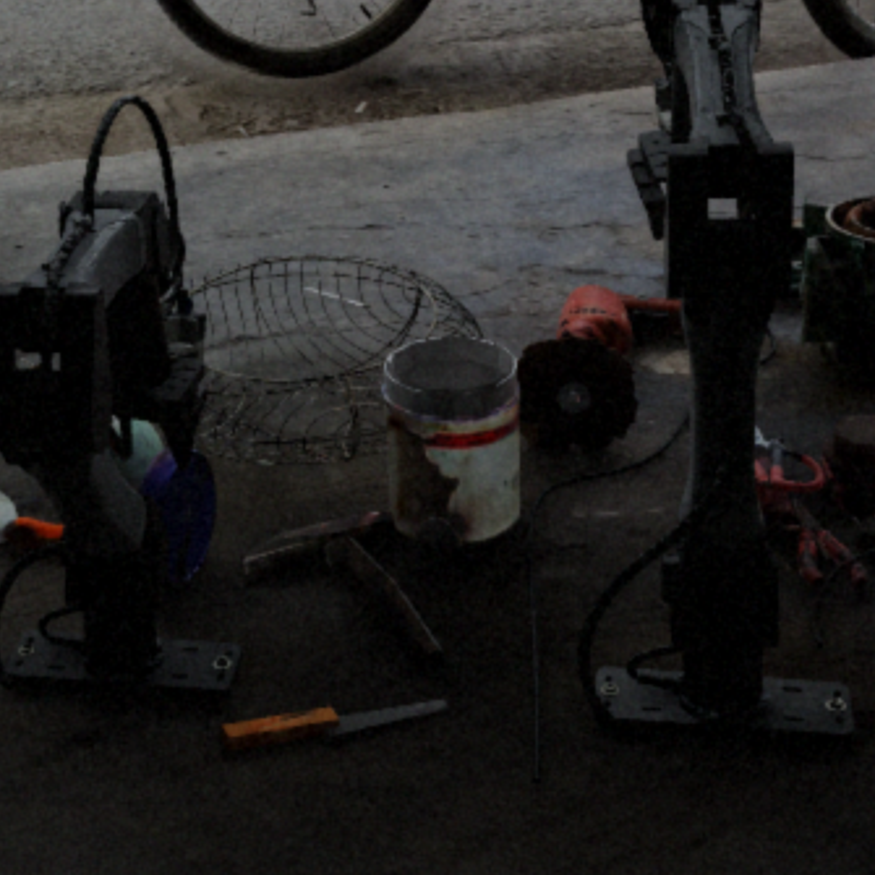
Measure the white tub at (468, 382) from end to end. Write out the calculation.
True span ≈ 19.8 cm
Edge pixels: (450, 336), (450, 545)
Apparent span = 545 − 336 = 209 px
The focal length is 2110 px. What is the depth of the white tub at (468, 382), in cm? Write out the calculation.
Depth = focal length × true span / apparent span = 2110 × 19.8 / 209 = 199.9 cm
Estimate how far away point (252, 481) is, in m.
2.129
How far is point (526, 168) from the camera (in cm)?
283.6
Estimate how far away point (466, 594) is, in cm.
190.9
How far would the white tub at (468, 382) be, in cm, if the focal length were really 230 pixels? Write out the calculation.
Depth = focal length × true span / apparent span = 230 × 19.8 / 209 = 21.8 cm
